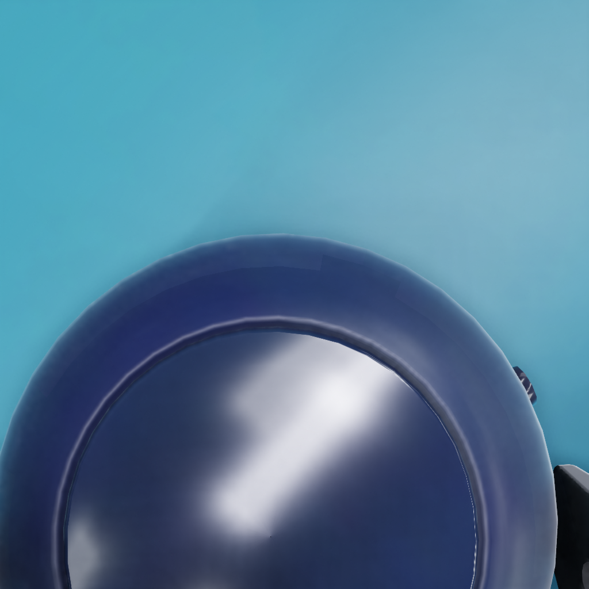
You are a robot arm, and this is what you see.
For the arm to point straight at the spot at (550, 14), its up/down shift in the gripper's own frame is 6.9cm up.
The approach depth from the fingertips to the spot at (136, 144) is about 4.7cm.
The up/down move of the end effector in its own frame that lines it up with the spot at (136, 144) is 4.8cm up.
The fingertips will meet the spot at (493, 212) after a gripper-frame move of 4.1cm right, 3.7cm up and 3.8cm forward.
The side-to-side move that centers the gripper on the spot at (550, 14) is 5.4cm right.
For alignment with the spot at (136, 144), the direction of travel is left.
